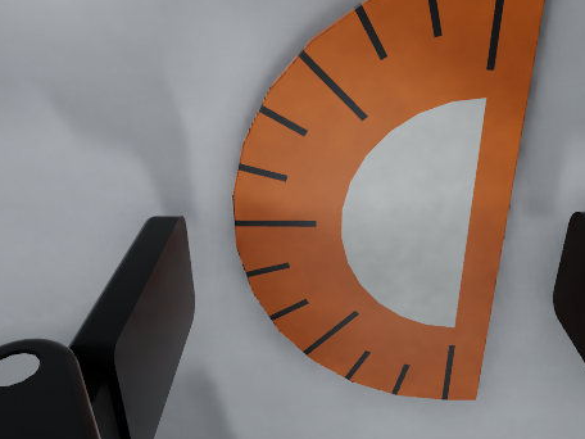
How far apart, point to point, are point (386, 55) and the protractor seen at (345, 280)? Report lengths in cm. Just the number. 4.7
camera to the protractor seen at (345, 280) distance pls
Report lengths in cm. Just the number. 11.9
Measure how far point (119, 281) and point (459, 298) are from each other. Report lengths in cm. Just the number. 7.3
